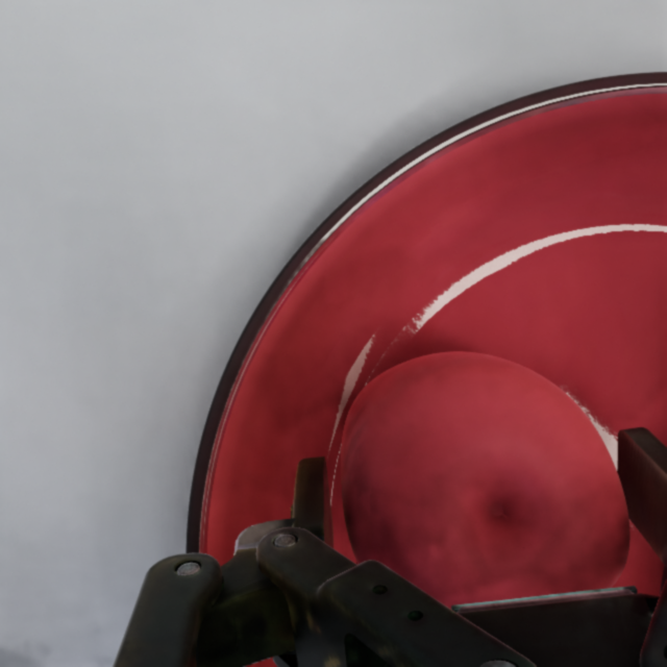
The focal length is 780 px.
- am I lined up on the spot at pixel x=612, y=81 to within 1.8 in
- Nope.
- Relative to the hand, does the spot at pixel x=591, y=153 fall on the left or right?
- Right.
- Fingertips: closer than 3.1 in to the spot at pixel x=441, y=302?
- Yep.
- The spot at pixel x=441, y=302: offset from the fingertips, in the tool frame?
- Left 0.004 m / up 0.039 m / forward 0.034 m.
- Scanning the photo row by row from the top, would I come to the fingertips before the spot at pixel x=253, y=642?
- Yep.
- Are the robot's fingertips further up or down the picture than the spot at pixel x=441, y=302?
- Down.
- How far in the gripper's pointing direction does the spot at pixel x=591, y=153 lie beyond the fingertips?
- 0.028 m.
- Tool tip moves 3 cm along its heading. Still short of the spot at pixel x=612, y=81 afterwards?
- Nope.
